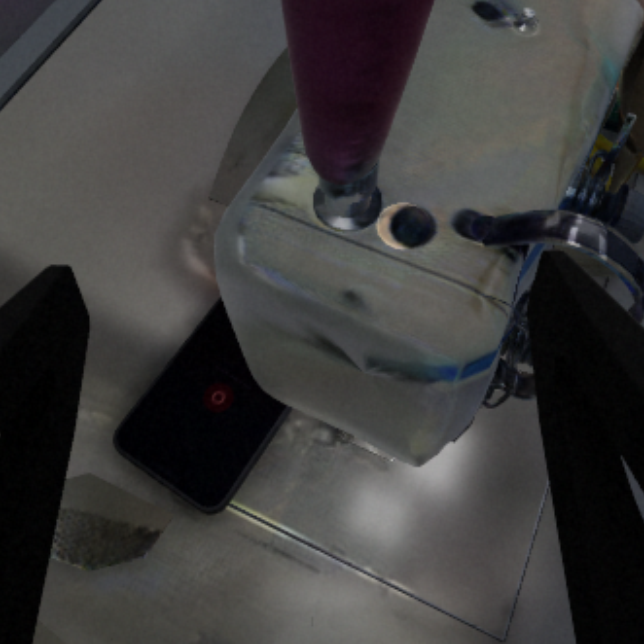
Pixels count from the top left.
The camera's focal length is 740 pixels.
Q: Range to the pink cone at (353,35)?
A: 0.133 metres
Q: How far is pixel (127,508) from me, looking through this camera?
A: 0.411 metres
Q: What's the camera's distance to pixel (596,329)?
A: 0.086 metres
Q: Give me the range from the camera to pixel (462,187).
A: 0.217 metres
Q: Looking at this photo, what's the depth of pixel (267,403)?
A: 0.425 metres
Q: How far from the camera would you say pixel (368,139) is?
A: 0.170 metres
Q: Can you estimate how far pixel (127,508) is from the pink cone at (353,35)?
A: 0.334 metres
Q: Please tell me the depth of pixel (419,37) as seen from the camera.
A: 0.144 metres
